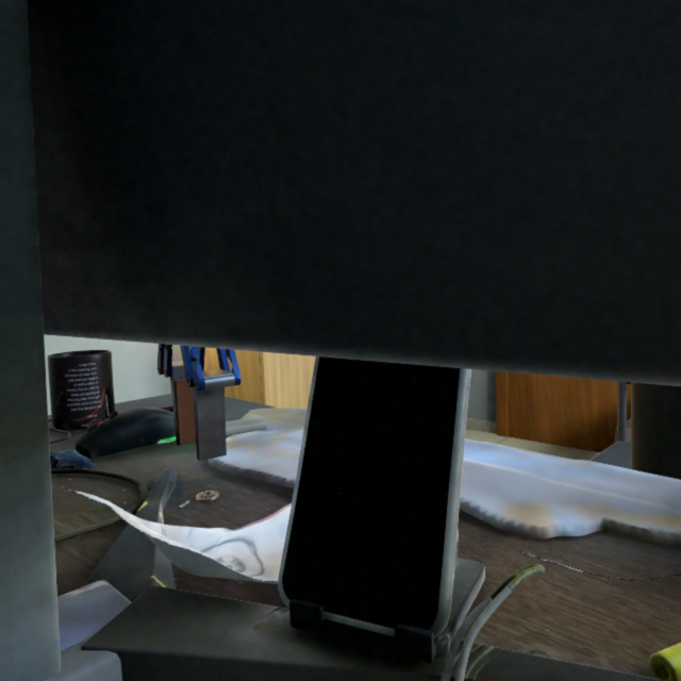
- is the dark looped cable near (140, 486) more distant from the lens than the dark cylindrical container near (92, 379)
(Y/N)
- N.
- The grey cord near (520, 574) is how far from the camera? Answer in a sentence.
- That's 23.6 cm.
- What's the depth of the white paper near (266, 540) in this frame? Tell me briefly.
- About 30.3 cm.
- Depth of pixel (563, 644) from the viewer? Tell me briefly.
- Around 24.9 cm.
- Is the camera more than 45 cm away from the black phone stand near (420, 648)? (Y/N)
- N.
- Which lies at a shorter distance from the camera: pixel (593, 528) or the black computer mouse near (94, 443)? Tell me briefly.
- Looks like pixel (593, 528).
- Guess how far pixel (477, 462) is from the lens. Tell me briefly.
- Looks like 47.0 cm.
